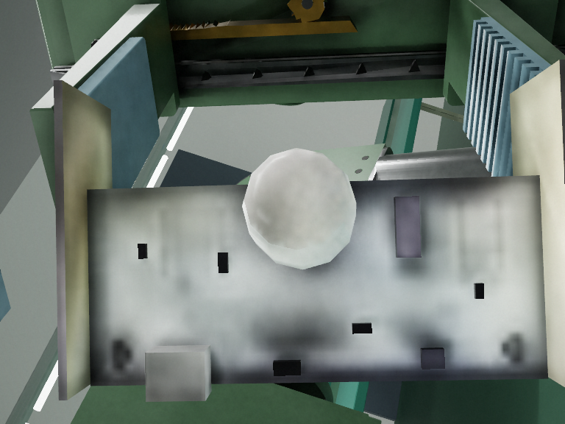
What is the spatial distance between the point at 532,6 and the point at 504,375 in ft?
0.351

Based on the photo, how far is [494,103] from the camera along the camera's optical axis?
0.370 ft

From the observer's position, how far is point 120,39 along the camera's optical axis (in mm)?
126

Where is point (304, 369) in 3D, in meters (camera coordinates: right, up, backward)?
(0.003, -0.023, -0.089)

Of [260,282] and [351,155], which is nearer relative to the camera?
[260,282]

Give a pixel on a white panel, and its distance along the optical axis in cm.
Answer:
(265, 279), 9.0 cm

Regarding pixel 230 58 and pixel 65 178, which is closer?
pixel 65 178

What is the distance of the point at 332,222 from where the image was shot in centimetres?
6.5

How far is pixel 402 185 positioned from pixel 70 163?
0.048 metres

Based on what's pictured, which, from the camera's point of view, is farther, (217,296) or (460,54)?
(460,54)

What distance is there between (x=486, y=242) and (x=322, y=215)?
0.118 ft

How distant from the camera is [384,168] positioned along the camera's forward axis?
54.4 cm

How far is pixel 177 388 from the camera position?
3.35 inches

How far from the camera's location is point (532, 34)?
0.113 m

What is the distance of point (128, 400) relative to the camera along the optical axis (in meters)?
0.407

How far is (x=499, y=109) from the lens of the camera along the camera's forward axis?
112 mm

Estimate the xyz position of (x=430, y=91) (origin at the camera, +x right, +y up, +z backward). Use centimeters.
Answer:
(4.4, 3.6, -18.2)

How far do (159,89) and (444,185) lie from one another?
0.089 m
